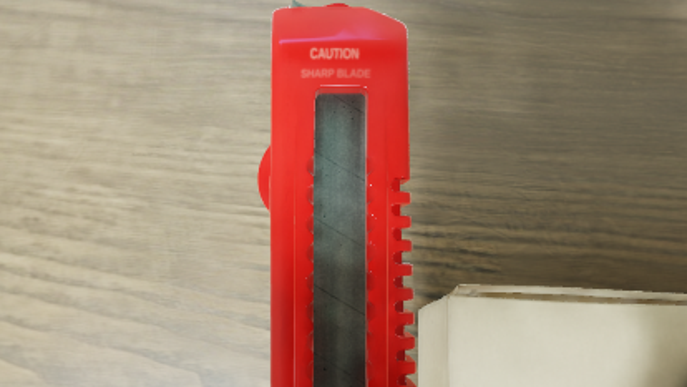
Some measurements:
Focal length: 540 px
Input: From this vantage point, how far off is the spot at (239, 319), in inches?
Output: 10.0 inches
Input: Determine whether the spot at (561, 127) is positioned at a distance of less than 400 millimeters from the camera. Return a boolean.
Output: true
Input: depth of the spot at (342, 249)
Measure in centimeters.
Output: 9.2 centimeters
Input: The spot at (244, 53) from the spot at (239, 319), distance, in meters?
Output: 0.138 meters
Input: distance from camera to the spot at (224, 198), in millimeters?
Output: 269 millimeters
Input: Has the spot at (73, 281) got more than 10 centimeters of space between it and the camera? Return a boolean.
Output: true
